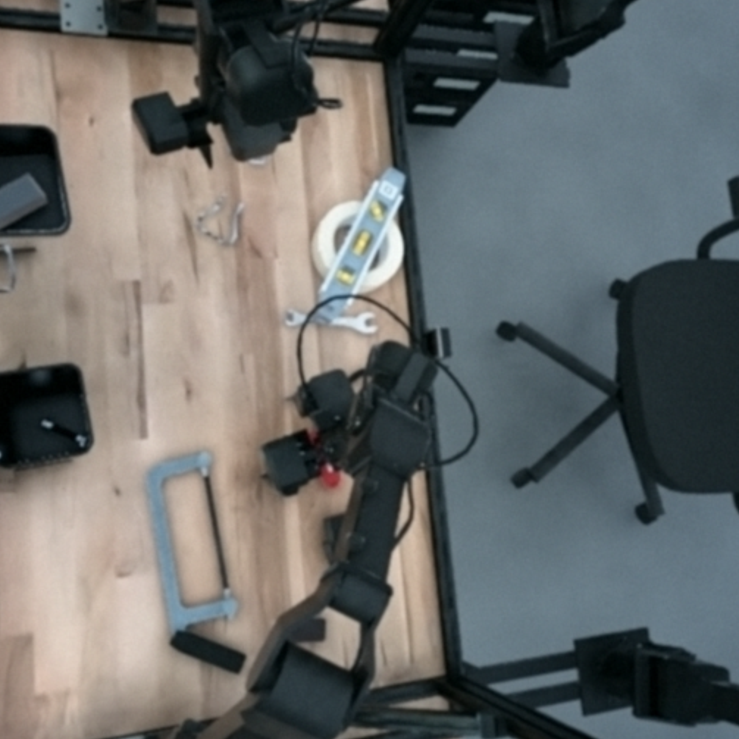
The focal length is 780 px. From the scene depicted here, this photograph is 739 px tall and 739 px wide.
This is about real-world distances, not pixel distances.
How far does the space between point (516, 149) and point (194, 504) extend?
4.887ft

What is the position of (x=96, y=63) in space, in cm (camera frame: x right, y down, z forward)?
(-35.2, -39.3, 99.9)

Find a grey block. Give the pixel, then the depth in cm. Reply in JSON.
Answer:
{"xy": [16, 199], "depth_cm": 66.9}

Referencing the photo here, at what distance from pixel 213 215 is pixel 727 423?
43.70 inches

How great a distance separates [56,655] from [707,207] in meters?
2.077

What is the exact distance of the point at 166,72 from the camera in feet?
3.368

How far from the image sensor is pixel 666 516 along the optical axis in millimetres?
2037

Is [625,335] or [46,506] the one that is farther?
[625,335]

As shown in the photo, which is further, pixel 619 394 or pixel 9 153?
pixel 619 394

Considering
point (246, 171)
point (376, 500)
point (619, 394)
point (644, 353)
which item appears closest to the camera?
point (376, 500)

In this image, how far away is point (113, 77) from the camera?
100.3cm

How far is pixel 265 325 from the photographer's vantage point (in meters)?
1.012

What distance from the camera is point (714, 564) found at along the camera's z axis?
81.11 inches

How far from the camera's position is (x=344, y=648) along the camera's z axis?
3.203 ft

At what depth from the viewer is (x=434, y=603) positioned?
102.3 cm

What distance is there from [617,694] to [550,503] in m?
0.929

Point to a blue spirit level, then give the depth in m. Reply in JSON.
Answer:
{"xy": [391, 182], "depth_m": 1.043}

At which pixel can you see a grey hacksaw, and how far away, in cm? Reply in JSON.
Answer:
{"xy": [187, 647], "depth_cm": 90.0}

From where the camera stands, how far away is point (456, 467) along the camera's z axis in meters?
1.873

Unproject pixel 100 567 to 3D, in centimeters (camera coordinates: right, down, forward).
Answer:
(-31.2, 23.1, 90.3)
